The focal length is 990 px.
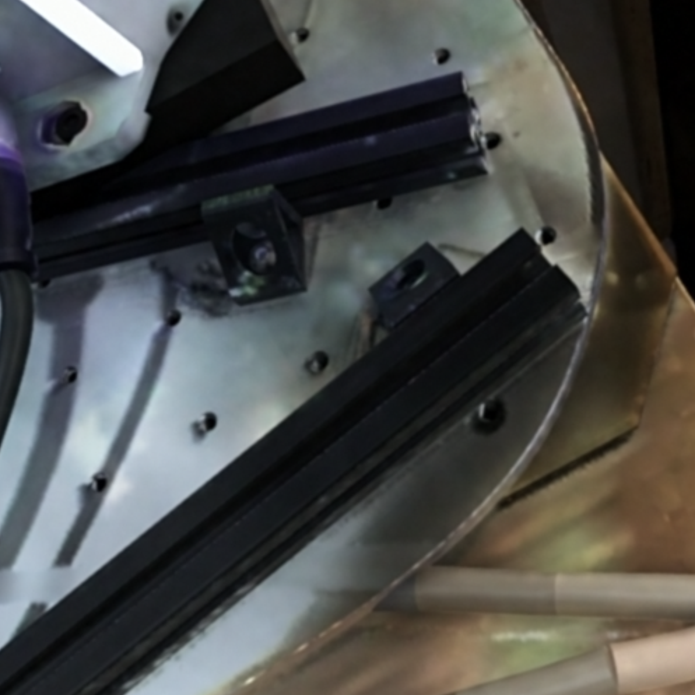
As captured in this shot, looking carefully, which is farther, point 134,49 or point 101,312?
point 101,312

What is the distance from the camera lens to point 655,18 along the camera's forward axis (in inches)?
26.77

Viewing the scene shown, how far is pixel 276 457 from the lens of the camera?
0.909 feet

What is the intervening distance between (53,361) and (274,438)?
0.105 meters

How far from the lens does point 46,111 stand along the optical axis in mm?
312

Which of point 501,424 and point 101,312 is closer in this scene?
point 501,424

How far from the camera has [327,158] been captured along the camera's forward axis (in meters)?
0.303

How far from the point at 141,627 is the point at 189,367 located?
0.084 meters

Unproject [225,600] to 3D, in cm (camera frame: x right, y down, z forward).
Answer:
(-3.3, 6.9, 28.7)

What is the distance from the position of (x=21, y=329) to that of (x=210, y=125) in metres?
0.091

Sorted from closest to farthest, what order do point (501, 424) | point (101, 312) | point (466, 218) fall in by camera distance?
point (501, 424), point (466, 218), point (101, 312)

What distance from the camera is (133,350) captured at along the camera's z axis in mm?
336

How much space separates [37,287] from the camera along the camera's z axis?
1.178 feet

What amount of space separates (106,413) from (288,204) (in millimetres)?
89

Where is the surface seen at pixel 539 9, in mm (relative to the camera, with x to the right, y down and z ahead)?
(102, -180, 507)

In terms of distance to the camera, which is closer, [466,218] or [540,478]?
[540,478]

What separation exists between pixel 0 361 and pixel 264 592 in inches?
3.82

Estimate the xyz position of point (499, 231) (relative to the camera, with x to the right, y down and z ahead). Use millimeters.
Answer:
(47, -36, 302)

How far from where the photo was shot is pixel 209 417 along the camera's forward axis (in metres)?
0.321

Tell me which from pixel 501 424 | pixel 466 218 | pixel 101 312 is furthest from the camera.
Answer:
pixel 101 312

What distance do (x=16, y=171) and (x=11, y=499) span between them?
0.349ft

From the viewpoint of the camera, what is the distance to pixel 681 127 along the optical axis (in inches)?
32.65

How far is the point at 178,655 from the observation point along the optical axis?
29.7 cm
